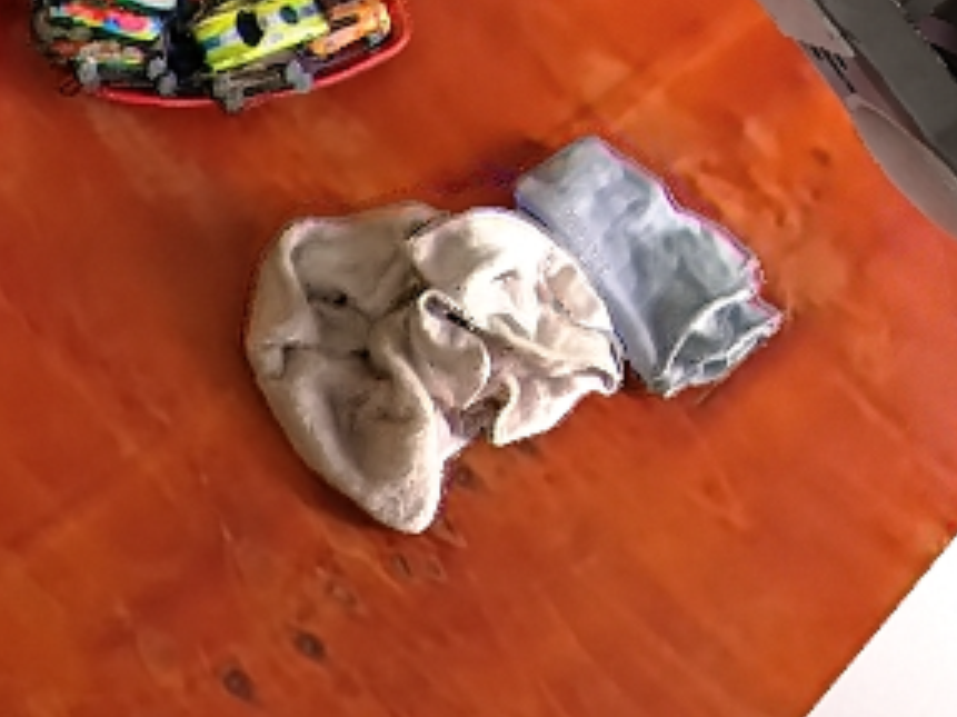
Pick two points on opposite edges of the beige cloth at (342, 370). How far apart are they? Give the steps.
Physical size ≈ 8.2 cm
Opposite edges: (257, 376), (429, 365)
Size in the image = √((429 − 257)² + (376 − 365)²) = 172 px
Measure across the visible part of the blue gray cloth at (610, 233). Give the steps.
Physical size ≈ 15.0 cm
Opposite edges: (540, 163), (740, 363)
Size in the image = √((740 − 540)² + (363 − 163)²) = 283 px
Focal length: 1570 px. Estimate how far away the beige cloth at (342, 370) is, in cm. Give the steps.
Depth = focal length × physical size ÷ size in the image = 1570 × 8.2 ÷ 172 = 74.8 cm
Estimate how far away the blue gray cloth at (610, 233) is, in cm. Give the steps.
Depth = focal length × physical size ÷ size in the image = 1570 × 15.0 ÷ 283 = 83.2 cm
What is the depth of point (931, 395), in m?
0.87
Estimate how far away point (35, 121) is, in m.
0.79
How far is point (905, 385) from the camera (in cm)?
86.6
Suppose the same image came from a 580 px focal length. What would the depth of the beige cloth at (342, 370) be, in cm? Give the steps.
Depth = focal length × physical size ÷ size in the image = 580 × 8.2 ÷ 172 = 27.7 cm
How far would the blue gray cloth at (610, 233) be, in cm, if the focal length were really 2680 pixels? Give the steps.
Depth = focal length × physical size ÷ size in the image = 2680 × 15.0 ÷ 283 = 142.0 cm
